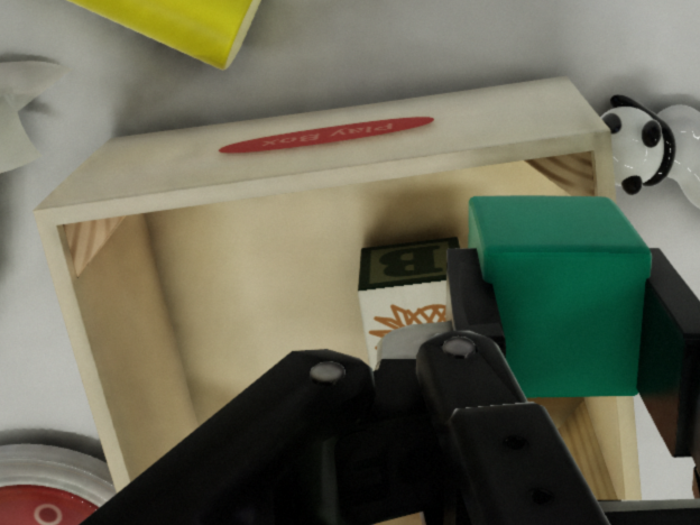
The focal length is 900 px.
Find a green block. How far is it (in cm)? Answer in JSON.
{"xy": [568, 329], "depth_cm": 15.7}
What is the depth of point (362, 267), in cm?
25.8
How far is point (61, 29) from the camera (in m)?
0.25
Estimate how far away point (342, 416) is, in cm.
11.3
